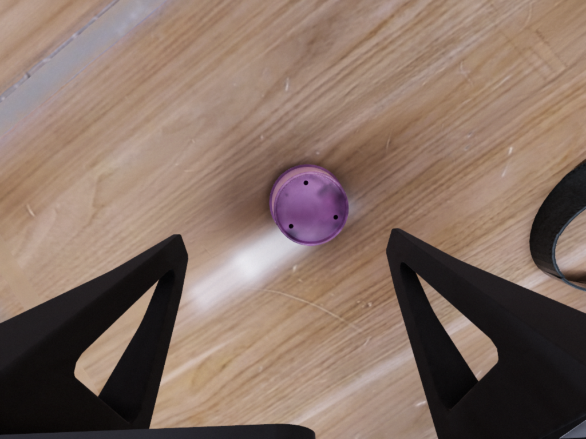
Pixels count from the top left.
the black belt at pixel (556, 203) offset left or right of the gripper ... Right: 21 centimeters
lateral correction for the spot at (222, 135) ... Left: 5 centimeters
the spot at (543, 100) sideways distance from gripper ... Right: 20 centimeters
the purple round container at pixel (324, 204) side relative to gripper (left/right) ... Right
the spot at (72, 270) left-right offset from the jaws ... Left: 18 centimeters
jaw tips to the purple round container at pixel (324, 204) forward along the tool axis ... 6 centimeters
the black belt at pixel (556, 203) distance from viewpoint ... 21 centimeters
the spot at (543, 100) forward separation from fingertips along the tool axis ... 12 centimeters
